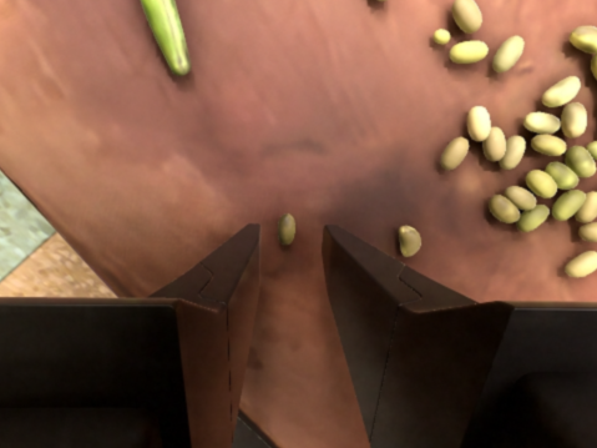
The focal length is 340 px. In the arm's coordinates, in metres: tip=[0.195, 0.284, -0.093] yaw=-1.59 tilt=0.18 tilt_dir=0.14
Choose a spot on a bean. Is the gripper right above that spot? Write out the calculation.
Bean: pixel (576, 122)
Spot straight below the gripper: (290, 233)
Error right in the image ~ 0.091 m
Error up in the image ~ 0.039 m
Image right, in the arm's axes = (cos(yaw), sin(yaw)) = (cos(-1.59), sin(-1.59)) = (-0.019, -1.000)
Image up, in the arm's axes = (-sin(yaw), cos(yaw)) = (1.000, -0.019)
Move = error right * image right + error up * image up = 0.091 * (-0.019, -1.000) + 0.039 * (1.000, -0.019) = (0.037, -0.092) m
New position = tip + move = (0.195, 0.284) + (0.037, -0.092) = (0.232, 0.192) m
Distance to move = sqrt(0.037**2 + (-0.092)**2) = 0.099 m
Lined up (within 0.02 m)? 0.099 >= 0.02, so no
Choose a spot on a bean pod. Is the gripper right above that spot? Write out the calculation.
Bean pod: pixel (167, 31)
Spot straight below the gripper: (290, 233)
Error right in the image ~ -0.038 m
Error up in the image ~ 0.062 m
Image right, in the arm's axes = (cos(yaw), sin(yaw)) = (cos(-1.59), sin(-1.59)) = (-0.019, -1.000)
Image up, in the arm's axes = (-sin(yaw), cos(yaw)) = (1.000, -0.019)
Move = error right * image right + error up * image up = -0.038 * (-0.019, -1.000) + 0.062 * (1.000, -0.019) = (0.063, 0.037) m
New position = tip + move = (0.195, 0.284) + (0.063, 0.037) = (0.258, 0.321) m
Distance to move = sqrt(0.063**2 + 0.037**2) = 0.073 m
Lined up (within 0.02 m)? 0.073 >= 0.02, so no
